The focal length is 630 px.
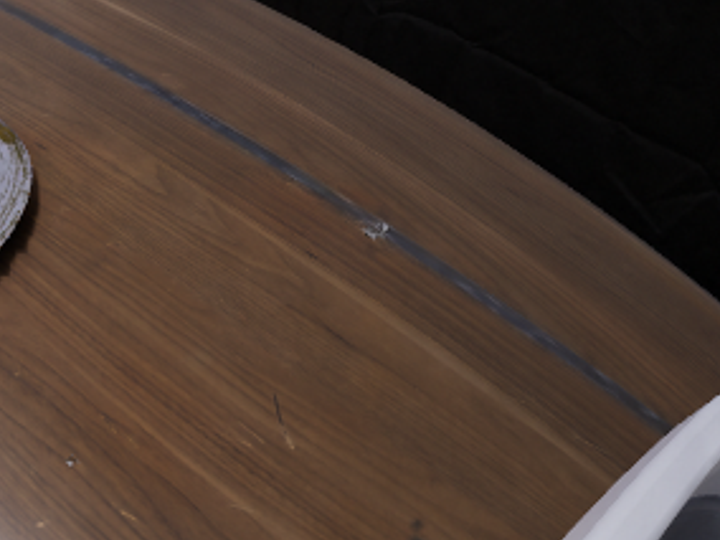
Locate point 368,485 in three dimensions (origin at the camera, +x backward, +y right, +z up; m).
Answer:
(-0.340, 0.004, -0.121)

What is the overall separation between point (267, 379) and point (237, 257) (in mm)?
104

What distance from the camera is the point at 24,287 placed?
1.199ft

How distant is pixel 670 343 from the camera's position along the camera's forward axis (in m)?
0.537

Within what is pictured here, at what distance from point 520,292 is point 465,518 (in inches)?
8.75

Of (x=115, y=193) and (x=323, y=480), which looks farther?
(x=115, y=193)

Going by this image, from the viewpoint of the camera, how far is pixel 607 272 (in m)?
0.580

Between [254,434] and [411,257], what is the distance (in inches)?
8.27

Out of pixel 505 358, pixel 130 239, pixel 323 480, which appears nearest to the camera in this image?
pixel 323 480

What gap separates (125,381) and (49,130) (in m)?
0.263

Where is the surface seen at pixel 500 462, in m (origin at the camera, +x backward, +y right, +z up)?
(-0.379, 0.089, -0.121)

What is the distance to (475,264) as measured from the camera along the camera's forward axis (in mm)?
516

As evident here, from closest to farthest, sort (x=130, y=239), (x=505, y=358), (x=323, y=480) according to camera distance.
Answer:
1. (x=323, y=480)
2. (x=130, y=239)
3. (x=505, y=358)

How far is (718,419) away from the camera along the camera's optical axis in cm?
14.6

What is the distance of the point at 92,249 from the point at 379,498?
250mm

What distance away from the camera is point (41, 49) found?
570 millimetres

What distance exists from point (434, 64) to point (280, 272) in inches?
15.47

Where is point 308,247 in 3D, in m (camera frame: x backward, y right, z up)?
(-0.467, -0.038, 0.017)

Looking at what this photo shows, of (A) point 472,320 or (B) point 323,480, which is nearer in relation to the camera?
(B) point 323,480

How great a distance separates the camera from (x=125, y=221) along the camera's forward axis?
0.431m

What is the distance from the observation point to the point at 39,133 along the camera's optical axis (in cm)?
47.6

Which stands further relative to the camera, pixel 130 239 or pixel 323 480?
pixel 130 239

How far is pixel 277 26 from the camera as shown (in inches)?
29.14
